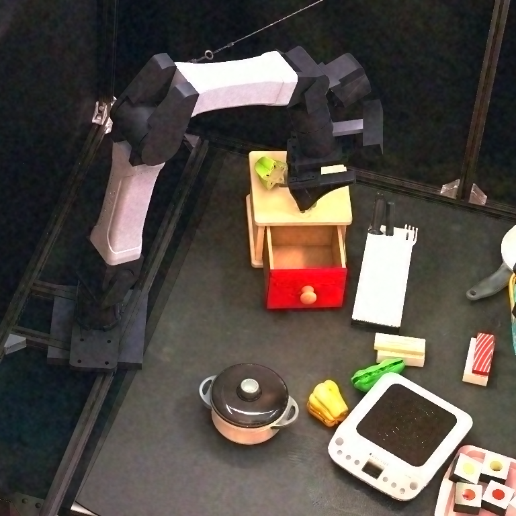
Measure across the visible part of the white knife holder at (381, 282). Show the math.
Real span ≈ 14.9 cm
Endpoints: (374, 329), (390, 235)
Apparent span = √((390 − 374)² + (329 − 235)²) = 95 px
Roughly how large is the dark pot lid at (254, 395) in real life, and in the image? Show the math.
Real span ≈ 11.4 cm
Endpoints: (209, 395), (288, 395)
Apparent span = 288 − 209 = 79 px
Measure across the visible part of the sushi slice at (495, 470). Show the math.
Real span ≈ 3.7 cm
Endpoints: (482, 467), (507, 473)
Apparent span = √((507 − 482)² + (473 − 467)²) = 26 px
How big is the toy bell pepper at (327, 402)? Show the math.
Real span ≈ 5.7 cm
Endpoints: (318, 384), (335, 419)
Apparent span = √((335 − 318)² + (419 − 384)²) = 39 px
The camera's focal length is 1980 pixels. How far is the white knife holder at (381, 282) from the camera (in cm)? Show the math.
Depth = focal length × real span ÷ apparent span = 1980 × 14.9 ÷ 95 = 310.5 cm
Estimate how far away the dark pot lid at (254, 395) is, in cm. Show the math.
Depth = focal length × real span ÷ apparent span = 1980 × 11.4 ÷ 79 = 285.7 cm
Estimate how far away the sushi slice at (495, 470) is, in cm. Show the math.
Depth = focal length × real span ÷ apparent span = 1980 × 3.7 ÷ 26 = 281.8 cm
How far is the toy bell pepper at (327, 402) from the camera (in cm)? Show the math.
Depth = focal length × real span ÷ apparent span = 1980 × 5.7 ÷ 39 = 289.4 cm
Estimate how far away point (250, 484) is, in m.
2.811
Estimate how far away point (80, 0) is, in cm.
293.5
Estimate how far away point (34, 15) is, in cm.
276.5
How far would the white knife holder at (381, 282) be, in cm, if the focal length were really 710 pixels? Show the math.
Depth = focal length × real span ÷ apparent span = 710 × 14.9 ÷ 95 = 111.4 cm
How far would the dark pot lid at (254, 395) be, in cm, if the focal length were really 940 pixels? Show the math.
Depth = focal length × real span ÷ apparent span = 940 × 11.4 ÷ 79 = 135.6 cm
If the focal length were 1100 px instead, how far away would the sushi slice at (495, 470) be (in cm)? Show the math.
Depth = focal length × real span ÷ apparent span = 1100 × 3.7 ÷ 26 = 156.5 cm
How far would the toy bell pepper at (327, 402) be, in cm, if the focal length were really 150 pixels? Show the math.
Depth = focal length × real span ÷ apparent span = 150 × 5.7 ÷ 39 = 21.9 cm
